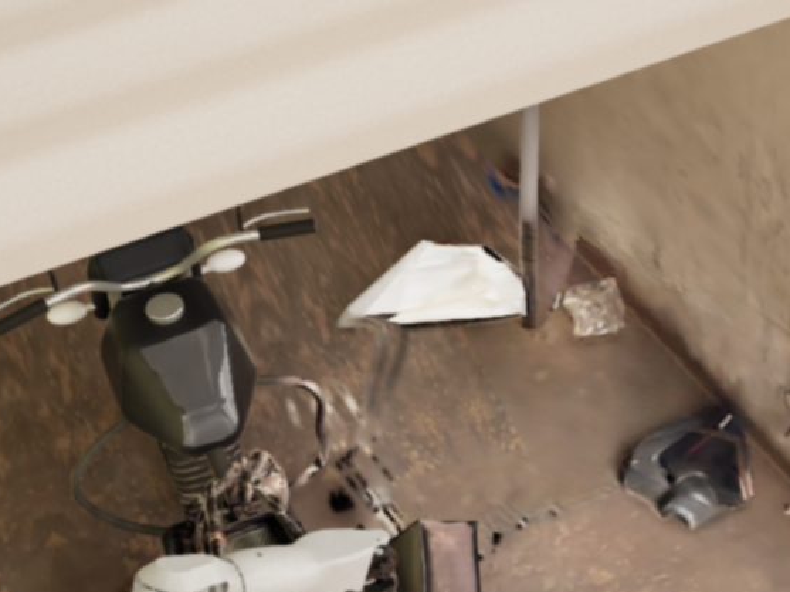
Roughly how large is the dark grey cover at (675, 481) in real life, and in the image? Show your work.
Actual size: about 27.0 cm
Endpoints: (634, 492), (738, 466)
Apparent size = sqrt((738 - 634)^2 + (492 - 466)^2) = 107 px
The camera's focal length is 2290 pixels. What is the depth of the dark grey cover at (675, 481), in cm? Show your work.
Depth = focal length * actual size / apparent size = 2290 * 27.0 / 107 = 577.9 cm
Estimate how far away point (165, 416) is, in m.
4.674
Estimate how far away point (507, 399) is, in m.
5.824
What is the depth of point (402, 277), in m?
5.765
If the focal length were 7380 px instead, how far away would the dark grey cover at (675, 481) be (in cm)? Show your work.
Depth = focal length * actual size / apparent size = 7380 * 27.0 / 107 = 1862.2 cm
